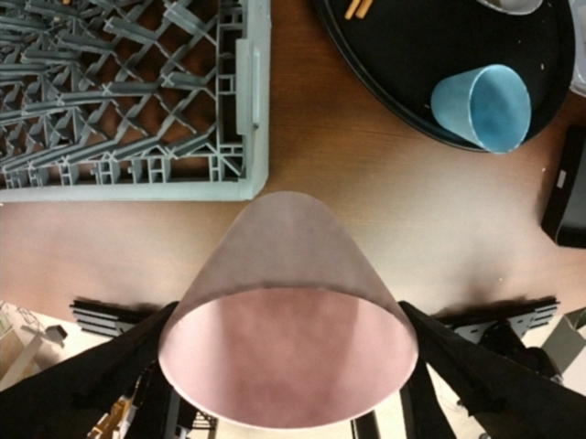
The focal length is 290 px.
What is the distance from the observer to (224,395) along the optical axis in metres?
0.09

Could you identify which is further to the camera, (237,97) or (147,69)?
(147,69)

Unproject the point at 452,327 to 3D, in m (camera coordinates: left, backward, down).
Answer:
(-0.238, -0.358, 0.162)

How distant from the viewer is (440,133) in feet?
0.83

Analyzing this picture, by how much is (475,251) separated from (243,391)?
362 millimetres

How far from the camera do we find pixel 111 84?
164 mm

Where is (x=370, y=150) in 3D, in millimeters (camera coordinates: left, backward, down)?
(-80, -283, -72)

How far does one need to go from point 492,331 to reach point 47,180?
2.242ft

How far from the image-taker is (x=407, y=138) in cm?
27.7

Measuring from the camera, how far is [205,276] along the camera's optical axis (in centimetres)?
6.9

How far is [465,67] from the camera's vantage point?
23.8 cm

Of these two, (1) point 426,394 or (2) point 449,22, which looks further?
(2) point 449,22

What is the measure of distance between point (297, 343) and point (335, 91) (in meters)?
0.23

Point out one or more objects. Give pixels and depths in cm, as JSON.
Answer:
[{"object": "blue cup", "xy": [494, 99], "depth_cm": 21.5}, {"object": "grey dishwasher rack", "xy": [255, 73], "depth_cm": 19.6}, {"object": "pink cup", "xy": [253, 309], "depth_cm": 13.4}]

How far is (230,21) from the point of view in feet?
0.75

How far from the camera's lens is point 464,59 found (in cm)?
23.5

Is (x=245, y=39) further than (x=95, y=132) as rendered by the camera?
No

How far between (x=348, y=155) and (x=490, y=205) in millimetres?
206
